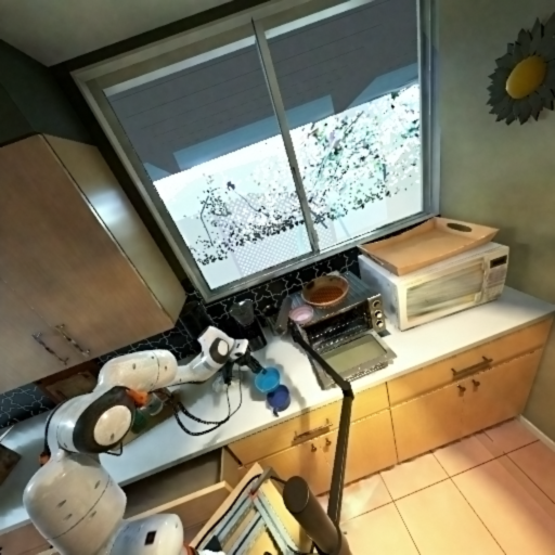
What's the 3D distance the pink container located at [305, 317] to the drawer located at [420, 381]?

about 612 mm

camera to the light blue bowl located at [271, 385] distance pls

about 972 mm

Could you estimate how far the pink container located at [305, 317] is from the camera?

about 1058 mm

Find the distance between pixel [10, 394] and the camera.

about 1390 mm

how far away is the drawer located at [420, 381] from the camera in this shot

about 1020 mm

I'm trying to tell which is farther from the camera, pixel [16, 278] or pixel [528, 505].

pixel [528, 505]

Compute the depth of the white microwave located at [413, 295] in camera coordinates.

about 1001 mm

Which is nearer to us in this shot, pixel [553, 241] or pixel [54, 521]?

pixel [54, 521]

